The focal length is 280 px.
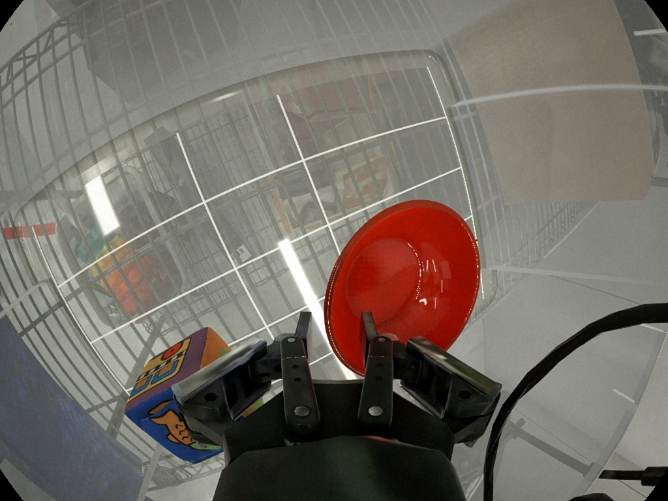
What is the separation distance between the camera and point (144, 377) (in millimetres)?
160

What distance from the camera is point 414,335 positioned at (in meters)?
0.265

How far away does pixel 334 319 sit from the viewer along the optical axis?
8.68 inches

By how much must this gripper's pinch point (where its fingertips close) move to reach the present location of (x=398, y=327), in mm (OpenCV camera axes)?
(65, 29, 85)

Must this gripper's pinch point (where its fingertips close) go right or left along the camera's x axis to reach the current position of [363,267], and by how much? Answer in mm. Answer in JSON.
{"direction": "right", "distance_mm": 25}

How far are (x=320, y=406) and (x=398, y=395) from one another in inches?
1.27

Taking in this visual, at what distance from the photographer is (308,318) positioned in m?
0.170

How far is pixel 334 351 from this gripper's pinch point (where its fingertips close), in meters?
0.028

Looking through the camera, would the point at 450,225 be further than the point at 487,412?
Yes

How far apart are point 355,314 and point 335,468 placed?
0.217 metres

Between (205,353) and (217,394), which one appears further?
(205,353)

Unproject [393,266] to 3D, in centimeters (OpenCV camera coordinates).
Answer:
(5.8, 1.6, 26.4)

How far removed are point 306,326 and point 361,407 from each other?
0.079m

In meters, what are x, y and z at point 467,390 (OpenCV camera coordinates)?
(0.054, 0.057, 0.093)

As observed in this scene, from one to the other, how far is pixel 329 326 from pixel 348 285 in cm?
6.4

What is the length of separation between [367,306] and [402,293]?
4.1 cm

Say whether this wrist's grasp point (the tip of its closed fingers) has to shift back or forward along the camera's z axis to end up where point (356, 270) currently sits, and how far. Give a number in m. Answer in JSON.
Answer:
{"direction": "forward", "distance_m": 0.065}

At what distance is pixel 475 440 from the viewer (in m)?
0.091

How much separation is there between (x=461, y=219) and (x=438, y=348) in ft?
0.439

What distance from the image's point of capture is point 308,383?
0.098 m

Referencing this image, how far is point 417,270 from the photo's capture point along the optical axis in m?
0.275

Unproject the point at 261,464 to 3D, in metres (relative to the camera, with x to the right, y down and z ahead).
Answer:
(-0.016, 0.048, 0.047)

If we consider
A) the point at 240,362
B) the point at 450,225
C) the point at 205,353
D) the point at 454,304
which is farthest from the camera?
the point at 454,304

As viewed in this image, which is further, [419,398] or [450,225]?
[450,225]

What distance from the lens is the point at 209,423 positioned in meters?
0.085

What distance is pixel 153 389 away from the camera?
0.137 metres

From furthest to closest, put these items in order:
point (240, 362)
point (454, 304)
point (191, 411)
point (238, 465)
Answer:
point (454, 304)
point (240, 362)
point (191, 411)
point (238, 465)
